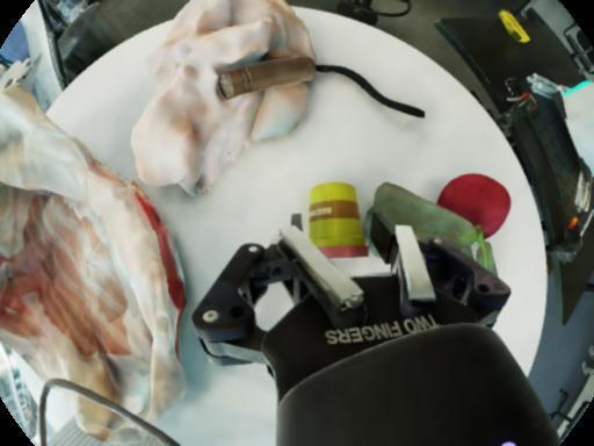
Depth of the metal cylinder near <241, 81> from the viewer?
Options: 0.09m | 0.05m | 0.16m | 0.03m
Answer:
0.16m
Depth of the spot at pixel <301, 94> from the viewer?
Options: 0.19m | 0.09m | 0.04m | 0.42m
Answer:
0.19m
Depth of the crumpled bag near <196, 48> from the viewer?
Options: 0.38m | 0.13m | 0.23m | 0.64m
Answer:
0.13m
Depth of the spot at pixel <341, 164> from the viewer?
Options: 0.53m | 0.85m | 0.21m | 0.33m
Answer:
0.21m
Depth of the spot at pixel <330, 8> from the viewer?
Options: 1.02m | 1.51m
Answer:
1.02m
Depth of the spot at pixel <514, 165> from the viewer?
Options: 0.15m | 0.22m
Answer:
0.22m
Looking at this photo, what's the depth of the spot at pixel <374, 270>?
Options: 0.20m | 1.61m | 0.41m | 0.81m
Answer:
0.20m
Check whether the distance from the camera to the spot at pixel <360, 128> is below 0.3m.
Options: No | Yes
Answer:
Yes
